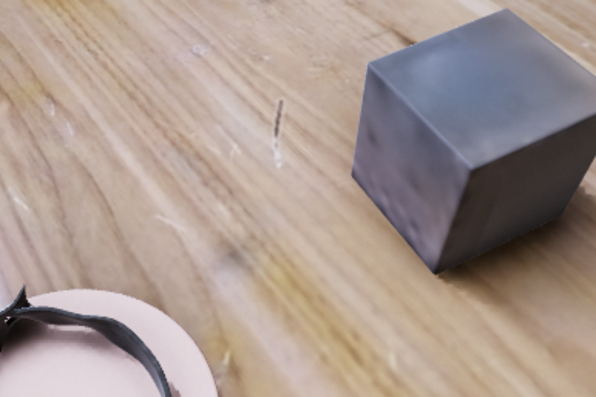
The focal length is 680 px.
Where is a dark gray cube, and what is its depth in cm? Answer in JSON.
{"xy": [445, 161], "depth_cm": 19.7}
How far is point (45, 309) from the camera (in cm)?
21.0
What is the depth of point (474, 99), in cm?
20.1
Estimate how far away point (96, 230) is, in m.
0.25
